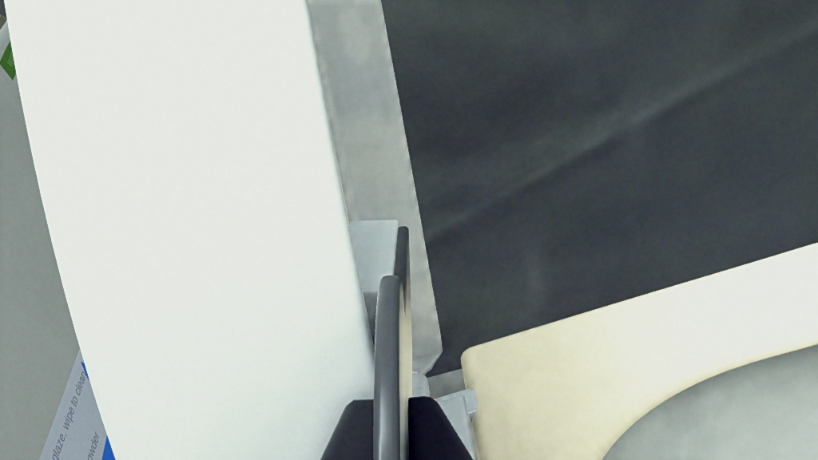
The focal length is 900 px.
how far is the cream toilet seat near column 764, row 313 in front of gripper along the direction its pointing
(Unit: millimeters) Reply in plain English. The gripper's remaining advance to be level with the cream toilet seat is 278 mm.
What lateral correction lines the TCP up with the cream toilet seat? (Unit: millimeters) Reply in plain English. The left/right gap between the gripper fingers and the cream toilet seat measures 201 mm right.
